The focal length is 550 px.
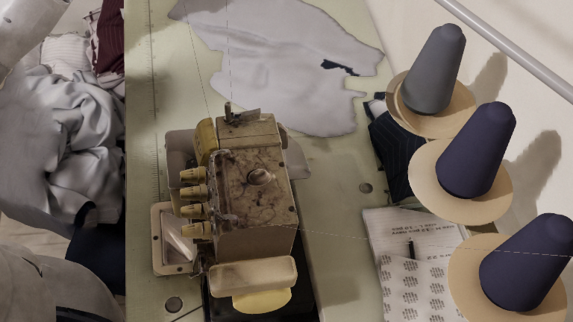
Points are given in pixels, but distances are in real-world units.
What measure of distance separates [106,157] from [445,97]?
1195 millimetres

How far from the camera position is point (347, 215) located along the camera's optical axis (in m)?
0.960

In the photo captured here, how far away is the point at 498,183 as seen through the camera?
2.281ft

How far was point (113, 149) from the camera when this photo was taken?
5.495 feet

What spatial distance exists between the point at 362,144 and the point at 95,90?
102.1cm

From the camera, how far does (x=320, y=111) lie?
1095 mm

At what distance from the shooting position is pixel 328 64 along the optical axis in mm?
1182

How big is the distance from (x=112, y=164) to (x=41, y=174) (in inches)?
7.81

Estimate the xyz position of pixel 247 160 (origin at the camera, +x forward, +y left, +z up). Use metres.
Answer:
(0.760, 0.054, 0.001)

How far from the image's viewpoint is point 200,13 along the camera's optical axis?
48.99 inches

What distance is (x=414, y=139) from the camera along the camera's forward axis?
984mm

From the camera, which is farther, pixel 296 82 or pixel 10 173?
pixel 10 173

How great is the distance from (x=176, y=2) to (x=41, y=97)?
2.246 ft

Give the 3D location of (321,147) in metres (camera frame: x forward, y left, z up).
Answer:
(1.046, -0.067, 0.025)

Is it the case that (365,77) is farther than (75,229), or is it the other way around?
(75,229)

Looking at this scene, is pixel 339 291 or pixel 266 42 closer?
pixel 339 291

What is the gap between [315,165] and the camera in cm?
101.9
